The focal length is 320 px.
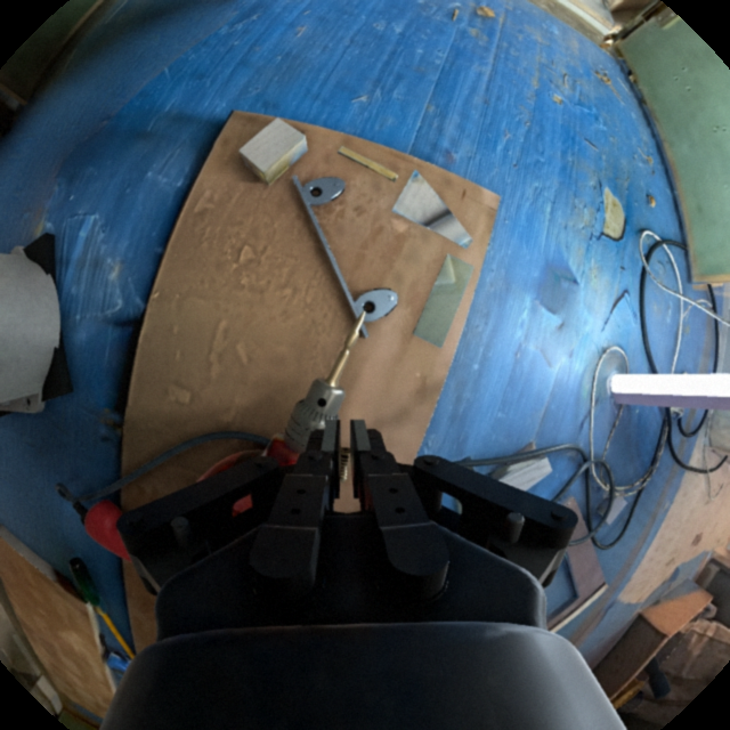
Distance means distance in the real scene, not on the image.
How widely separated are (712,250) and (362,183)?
477 millimetres

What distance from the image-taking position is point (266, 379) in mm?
230

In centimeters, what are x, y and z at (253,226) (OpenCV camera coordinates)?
(-8.3, -10.4, 21.7)

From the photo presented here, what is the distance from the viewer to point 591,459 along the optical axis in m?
0.283

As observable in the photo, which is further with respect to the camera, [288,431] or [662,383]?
[662,383]

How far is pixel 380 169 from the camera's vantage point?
0.219 m

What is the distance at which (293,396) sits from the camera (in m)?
0.234

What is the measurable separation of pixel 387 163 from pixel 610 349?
29.4 centimetres

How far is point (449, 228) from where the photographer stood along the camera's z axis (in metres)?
0.230

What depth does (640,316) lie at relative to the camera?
287 millimetres

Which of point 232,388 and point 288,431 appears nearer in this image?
point 288,431

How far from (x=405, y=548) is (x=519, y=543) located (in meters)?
0.040

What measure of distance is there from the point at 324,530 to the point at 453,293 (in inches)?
8.08

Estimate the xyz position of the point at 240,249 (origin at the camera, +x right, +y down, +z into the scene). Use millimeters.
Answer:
(-93, -86, 218)

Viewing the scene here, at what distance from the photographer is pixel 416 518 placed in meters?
0.069

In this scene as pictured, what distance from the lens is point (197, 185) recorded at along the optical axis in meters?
0.207

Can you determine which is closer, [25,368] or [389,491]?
[389,491]
